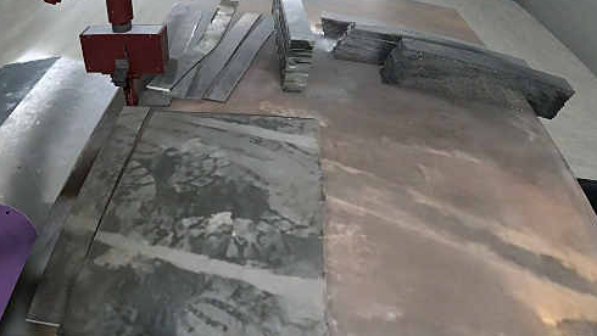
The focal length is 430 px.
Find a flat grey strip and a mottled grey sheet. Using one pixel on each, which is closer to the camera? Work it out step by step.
Flat grey strip: at (40, 309), depth ~ 49.8 cm
Mottled grey sheet: at (195, 224), depth ~ 61.6 cm
Depths: 49.8 < 61.6
Answer: flat grey strip
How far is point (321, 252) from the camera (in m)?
0.596
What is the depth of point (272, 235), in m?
0.612
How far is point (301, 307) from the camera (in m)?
0.534
